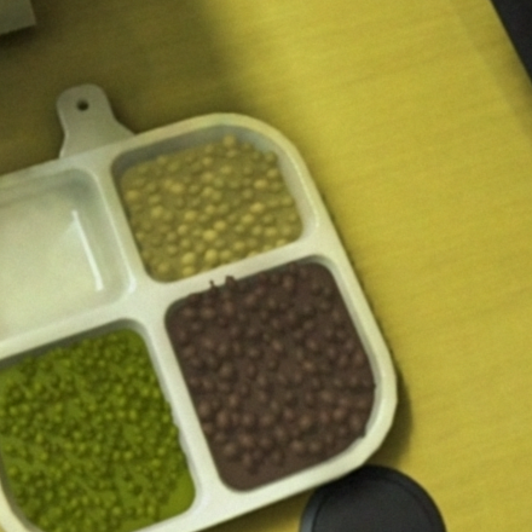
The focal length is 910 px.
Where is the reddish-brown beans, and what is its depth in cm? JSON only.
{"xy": [262, 343], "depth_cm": 37.6}
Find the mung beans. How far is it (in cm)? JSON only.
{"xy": [99, 450], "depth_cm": 35.7}
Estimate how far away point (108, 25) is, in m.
0.442
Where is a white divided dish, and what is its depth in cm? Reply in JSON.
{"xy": [16, 294], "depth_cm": 39.0}
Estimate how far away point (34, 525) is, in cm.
35.0
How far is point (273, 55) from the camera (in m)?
0.441
